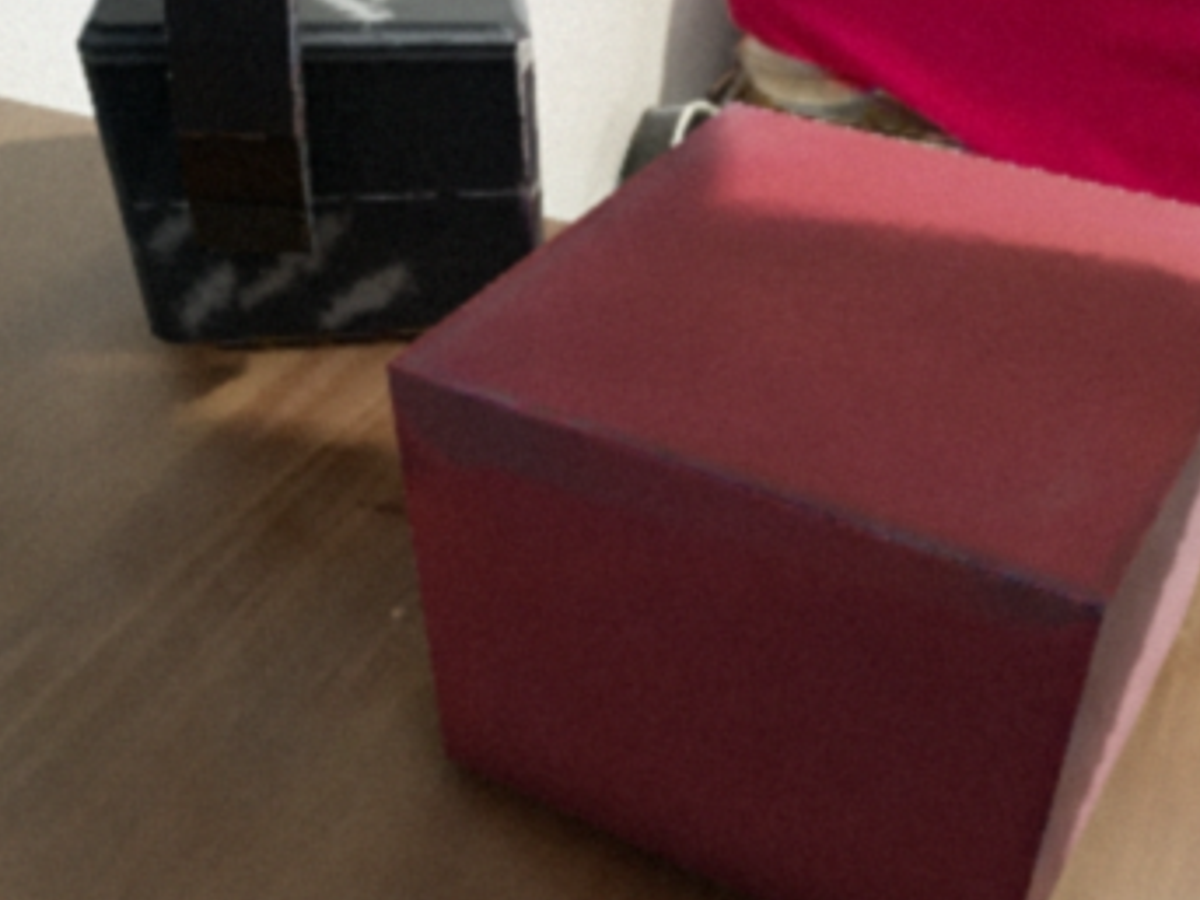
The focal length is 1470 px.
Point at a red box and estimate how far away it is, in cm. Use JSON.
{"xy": [900, 418], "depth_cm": 20.8}
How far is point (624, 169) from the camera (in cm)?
110.4
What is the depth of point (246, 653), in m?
0.300
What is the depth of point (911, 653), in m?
0.200
